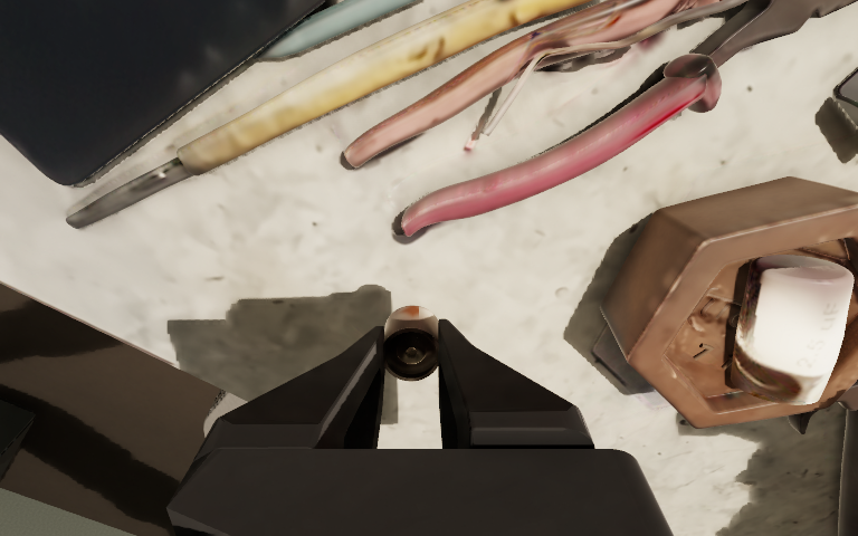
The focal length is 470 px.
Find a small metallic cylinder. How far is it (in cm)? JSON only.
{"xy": [411, 355], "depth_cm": 15.1}
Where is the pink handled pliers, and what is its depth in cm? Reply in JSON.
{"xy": [772, 20], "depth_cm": 14.8}
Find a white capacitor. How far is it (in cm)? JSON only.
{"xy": [775, 347], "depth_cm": 17.6}
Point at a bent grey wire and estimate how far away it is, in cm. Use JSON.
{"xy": [685, 16], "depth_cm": 12.7}
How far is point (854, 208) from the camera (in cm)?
15.5
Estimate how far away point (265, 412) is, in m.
0.081
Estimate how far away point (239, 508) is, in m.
0.066
